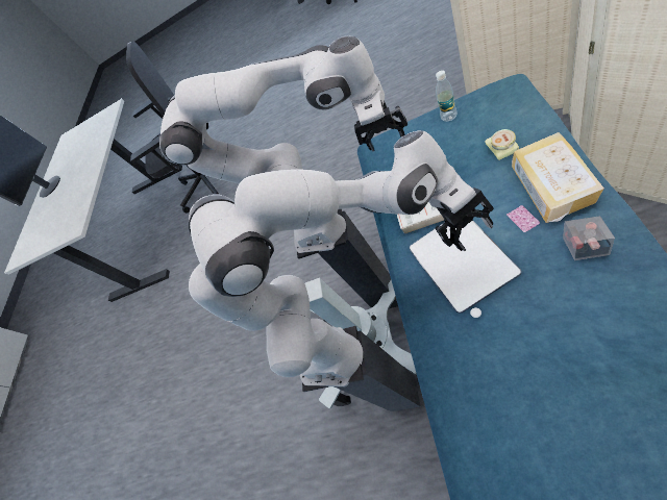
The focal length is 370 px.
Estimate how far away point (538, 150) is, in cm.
116.1
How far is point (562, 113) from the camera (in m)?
2.106
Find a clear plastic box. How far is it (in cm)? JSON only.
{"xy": [586, 239], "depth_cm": 96.5}
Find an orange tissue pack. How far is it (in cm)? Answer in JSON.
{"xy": [546, 185], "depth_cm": 109.5}
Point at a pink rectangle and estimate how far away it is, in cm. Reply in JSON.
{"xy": [525, 224], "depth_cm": 114.1}
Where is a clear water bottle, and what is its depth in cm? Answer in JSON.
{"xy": [442, 99], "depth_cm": 137.9}
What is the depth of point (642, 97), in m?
1.301
